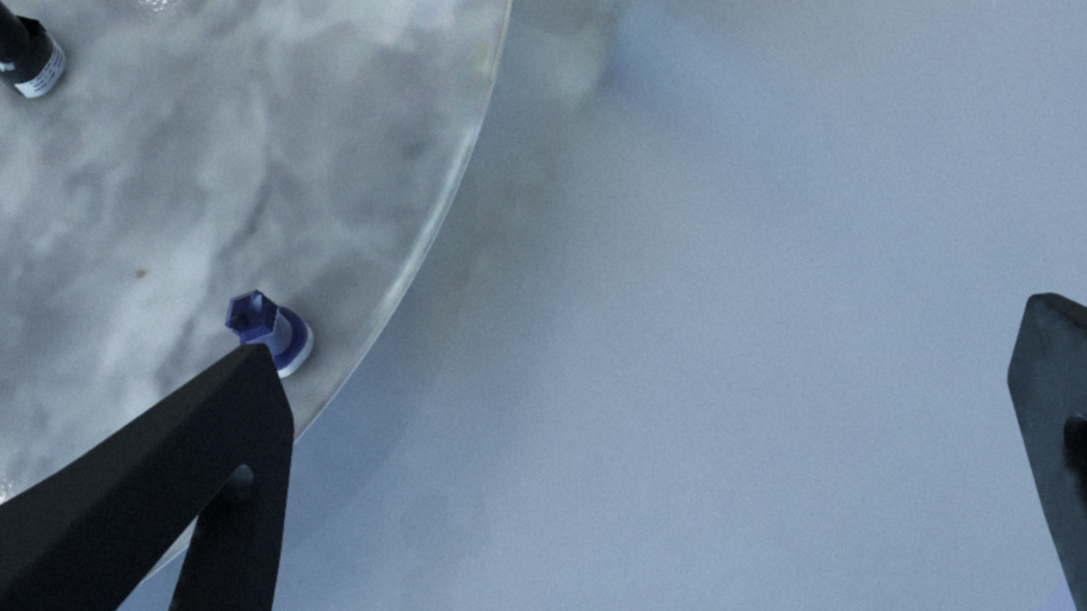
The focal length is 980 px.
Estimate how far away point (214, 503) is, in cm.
11.0
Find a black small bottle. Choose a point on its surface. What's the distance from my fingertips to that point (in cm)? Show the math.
Where the fingertips would meet: pixel (646, 357), depth ≈ 12.0 cm
Black small bottle: pixel (48, 68), depth ≈ 49.0 cm
Ahead = object depth − fingertip depth = 49.0 − 12.0 = 37.0 cm
Right of the fingertips ≈ -27.9 cm
Down from the fingertips ≈ -12.6 cm
Straight-line distance = √(ahead² + right² + down²) = √(37.0² + (-27.9)² + (-12.6)²) = 48.0 cm
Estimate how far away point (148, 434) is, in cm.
9.1
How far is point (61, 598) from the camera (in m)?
0.074
